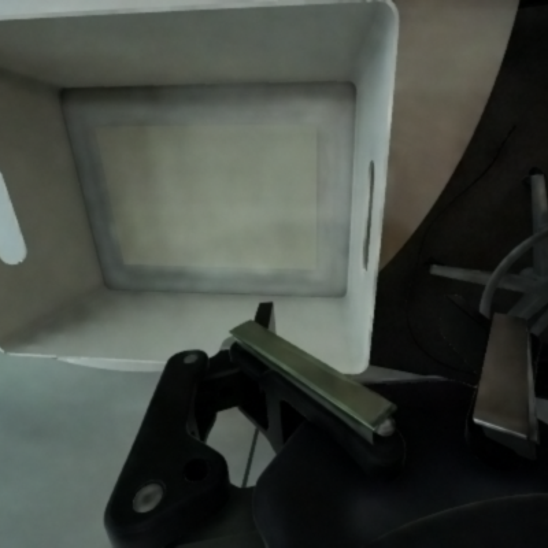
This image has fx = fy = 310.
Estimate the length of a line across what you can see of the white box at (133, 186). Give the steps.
Actual size ≈ 29.2 cm
Edge pixels: (133, 8), (133, 361)
Size in the image = 361 - 8 = 353 px
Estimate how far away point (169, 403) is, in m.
0.086
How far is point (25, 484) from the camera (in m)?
0.700
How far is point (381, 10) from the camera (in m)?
0.193
